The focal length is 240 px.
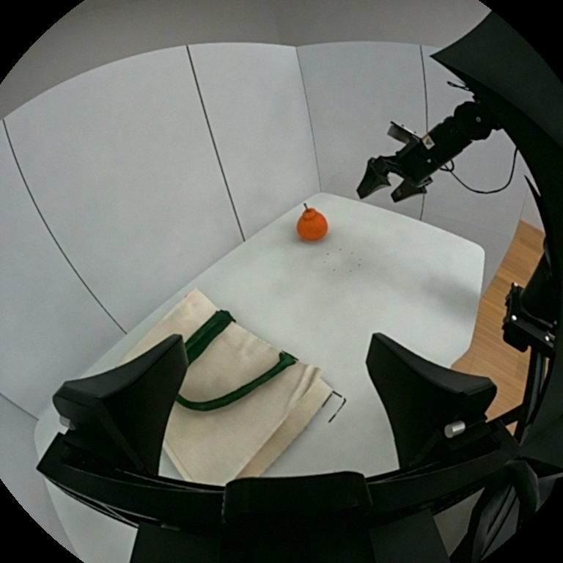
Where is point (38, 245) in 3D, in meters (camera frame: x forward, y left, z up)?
(0.271, 0.454, 0.066)

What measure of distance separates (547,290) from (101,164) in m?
0.83

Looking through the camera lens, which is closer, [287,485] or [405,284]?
[287,485]

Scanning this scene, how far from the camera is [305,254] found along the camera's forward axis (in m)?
0.57

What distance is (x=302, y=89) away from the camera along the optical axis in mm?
596

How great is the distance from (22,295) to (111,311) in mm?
218

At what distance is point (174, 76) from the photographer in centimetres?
32.8

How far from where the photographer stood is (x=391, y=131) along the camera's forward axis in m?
0.33

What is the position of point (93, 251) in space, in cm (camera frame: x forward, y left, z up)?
(36.8, 37.7, 5.9)

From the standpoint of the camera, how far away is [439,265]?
18.94 inches

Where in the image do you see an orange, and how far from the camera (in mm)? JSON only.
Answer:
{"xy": [312, 225], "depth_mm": 560}

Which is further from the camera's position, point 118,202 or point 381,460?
point 118,202

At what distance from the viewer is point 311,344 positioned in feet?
1.30

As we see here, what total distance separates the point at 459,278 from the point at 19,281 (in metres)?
0.93

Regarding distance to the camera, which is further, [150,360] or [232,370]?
[232,370]

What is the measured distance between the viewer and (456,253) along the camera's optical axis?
50.2cm

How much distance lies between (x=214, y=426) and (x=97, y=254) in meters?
0.39

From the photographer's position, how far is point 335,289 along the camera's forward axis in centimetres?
47.9
